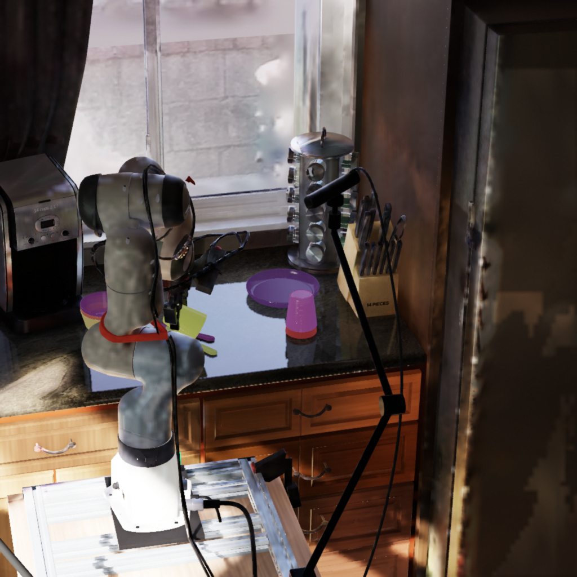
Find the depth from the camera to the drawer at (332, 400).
The camera is 3.75 m from the drawer at (332, 400).
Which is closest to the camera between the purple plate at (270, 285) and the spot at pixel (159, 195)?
That would be the spot at pixel (159, 195).
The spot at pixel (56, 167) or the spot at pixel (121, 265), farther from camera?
The spot at pixel (56, 167) is further away.
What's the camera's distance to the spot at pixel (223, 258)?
That's 3.57 m.
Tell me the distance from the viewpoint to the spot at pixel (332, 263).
I'd estimate 4.10 m.
